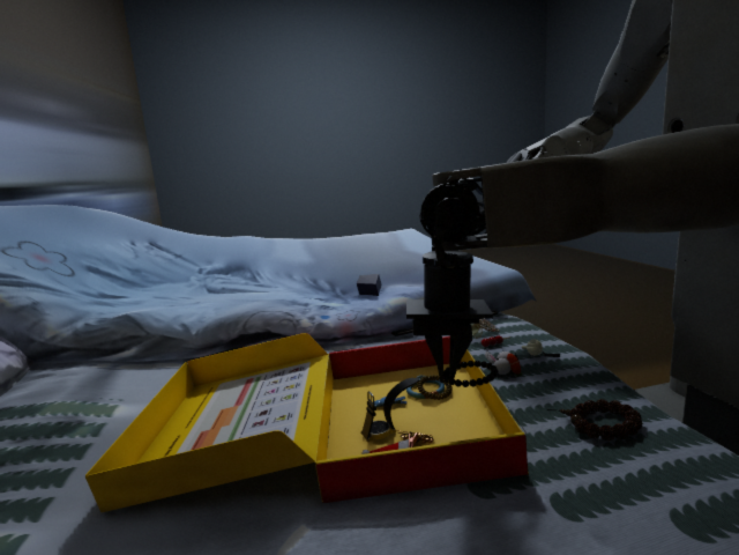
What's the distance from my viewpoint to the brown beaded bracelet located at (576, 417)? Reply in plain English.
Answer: 64.4 cm, roughly.
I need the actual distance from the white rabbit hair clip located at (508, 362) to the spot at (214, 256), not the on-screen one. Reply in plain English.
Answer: roughly 124.9 cm
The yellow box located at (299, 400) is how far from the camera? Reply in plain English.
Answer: Looks like 69.6 cm.
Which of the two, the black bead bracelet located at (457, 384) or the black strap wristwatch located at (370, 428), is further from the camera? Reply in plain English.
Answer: the black strap wristwatch
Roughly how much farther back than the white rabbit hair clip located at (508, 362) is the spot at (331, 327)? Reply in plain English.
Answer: The spot at (331, 327) is 23.8 cm farther back.
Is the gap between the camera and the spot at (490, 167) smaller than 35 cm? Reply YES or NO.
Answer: NO.
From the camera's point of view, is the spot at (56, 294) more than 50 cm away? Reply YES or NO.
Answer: YES.
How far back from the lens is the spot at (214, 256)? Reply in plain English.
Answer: Maybe 169.0 cm.
